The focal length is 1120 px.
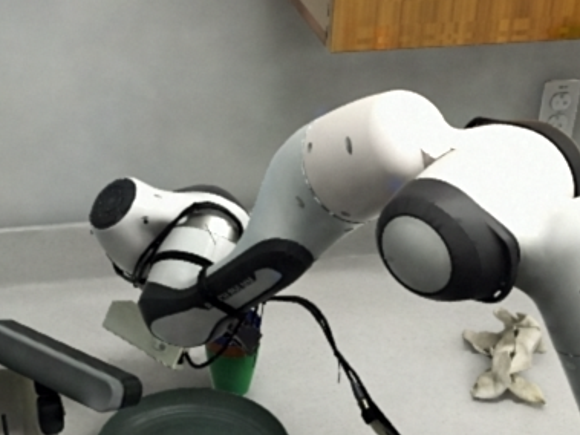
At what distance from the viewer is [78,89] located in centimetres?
164.8

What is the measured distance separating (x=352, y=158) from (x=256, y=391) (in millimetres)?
649

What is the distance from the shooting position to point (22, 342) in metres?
0.987

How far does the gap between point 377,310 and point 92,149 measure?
0.509m

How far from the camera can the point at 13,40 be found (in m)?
1.587

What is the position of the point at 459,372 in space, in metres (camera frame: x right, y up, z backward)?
(0.244, -0.225, -1.626)

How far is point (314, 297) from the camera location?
178.2 centimetres

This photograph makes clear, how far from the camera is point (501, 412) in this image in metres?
1.551

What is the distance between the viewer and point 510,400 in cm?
157.6

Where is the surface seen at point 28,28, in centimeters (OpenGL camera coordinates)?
(-37.6, 27.1, -158.4)

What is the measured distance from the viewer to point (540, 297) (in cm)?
92.0

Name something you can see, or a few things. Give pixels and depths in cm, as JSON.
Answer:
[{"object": "crumpled cloth", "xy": [518, 353], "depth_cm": 157.5}]

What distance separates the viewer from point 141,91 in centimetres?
167.4
